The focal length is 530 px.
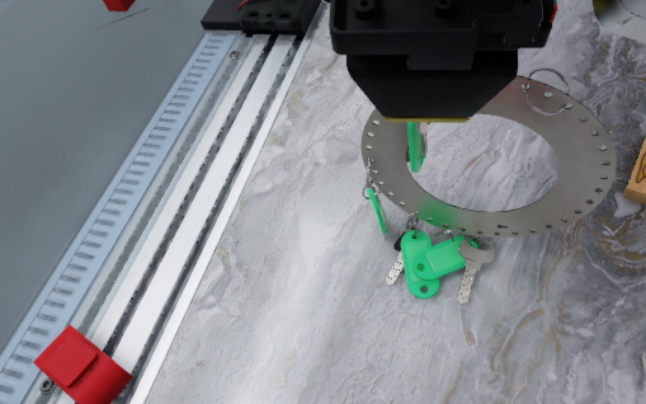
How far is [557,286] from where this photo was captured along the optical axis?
351 mm

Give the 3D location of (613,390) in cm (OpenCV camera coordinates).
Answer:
(16.9, 10.9, 31.0)

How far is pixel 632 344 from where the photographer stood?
0.322 m

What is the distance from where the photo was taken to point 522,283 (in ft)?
1.171

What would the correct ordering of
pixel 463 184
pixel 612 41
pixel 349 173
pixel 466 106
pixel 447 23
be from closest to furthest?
pixel 447 23 → pixel 466 106 → pixel 463 184 → pixel 349 173 → pixel 612 41

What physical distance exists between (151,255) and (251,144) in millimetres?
136

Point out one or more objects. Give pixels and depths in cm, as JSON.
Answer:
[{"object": "green key tag", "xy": [413, 127], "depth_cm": 26.3}]

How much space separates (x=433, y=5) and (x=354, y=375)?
0.832ft

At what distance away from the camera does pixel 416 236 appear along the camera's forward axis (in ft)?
1.259

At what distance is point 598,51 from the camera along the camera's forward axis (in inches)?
18.35

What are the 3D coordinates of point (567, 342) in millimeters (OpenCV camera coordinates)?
(152, 87, 330)

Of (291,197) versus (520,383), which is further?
(291,197)

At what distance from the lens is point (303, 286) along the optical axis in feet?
1.272

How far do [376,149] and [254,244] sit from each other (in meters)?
0.145

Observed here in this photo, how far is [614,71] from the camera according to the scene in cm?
44.9

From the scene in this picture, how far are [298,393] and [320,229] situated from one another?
0.123 metres

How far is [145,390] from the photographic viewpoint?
0.368m

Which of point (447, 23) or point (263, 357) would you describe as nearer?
point (447, 23)
